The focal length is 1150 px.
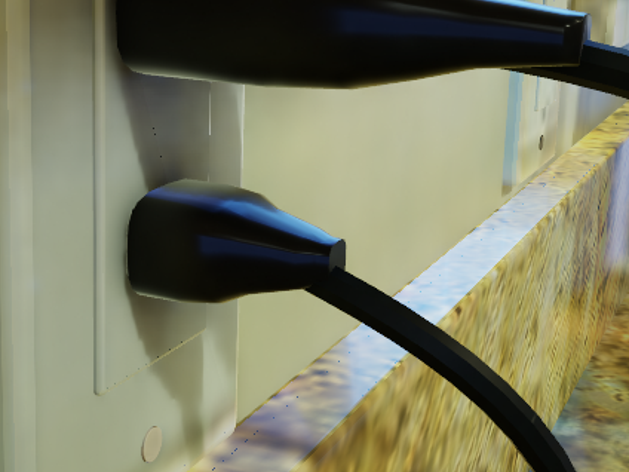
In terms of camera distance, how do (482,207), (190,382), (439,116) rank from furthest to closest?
(482,207) → (439,116) → (190,382)

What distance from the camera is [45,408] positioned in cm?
16.2

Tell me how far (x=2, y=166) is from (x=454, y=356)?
0.222 feet

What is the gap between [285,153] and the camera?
9.53 inches

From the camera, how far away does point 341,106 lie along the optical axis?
0.268m

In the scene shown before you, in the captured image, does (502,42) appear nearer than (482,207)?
Yes

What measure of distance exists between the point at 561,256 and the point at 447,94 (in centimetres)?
12.4

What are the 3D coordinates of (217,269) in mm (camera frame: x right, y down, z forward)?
(-14, 5, 168)

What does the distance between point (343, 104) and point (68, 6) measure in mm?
122

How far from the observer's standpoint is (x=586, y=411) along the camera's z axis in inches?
19.65

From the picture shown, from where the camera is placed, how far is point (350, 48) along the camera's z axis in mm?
149

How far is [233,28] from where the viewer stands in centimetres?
15.2

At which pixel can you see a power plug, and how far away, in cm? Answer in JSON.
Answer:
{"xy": [165, 30], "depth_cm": 15.7}

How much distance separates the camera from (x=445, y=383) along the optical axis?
30.7 centimetres

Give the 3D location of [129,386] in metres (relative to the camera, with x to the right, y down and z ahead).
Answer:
(-0.029, 0.024, 0.183)

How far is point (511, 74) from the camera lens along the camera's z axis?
1.370 feet

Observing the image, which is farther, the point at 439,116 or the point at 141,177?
the point at 439,116
